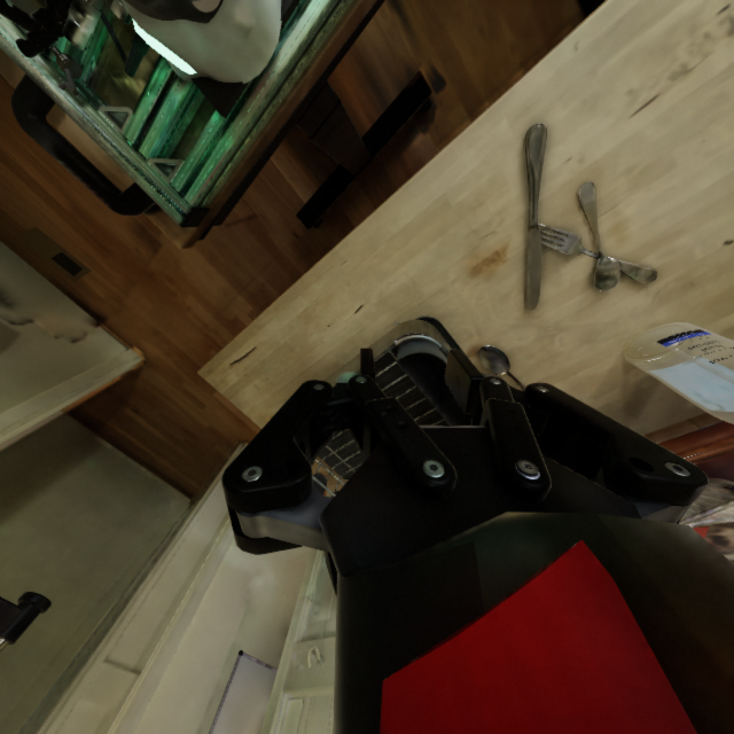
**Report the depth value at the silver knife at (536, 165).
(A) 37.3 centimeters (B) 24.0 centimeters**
A

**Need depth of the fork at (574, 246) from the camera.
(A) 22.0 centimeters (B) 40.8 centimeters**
B

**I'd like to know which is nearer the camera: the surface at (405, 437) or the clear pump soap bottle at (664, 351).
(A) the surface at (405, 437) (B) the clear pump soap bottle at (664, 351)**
A

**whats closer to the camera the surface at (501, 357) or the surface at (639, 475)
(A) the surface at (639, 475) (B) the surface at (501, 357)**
A

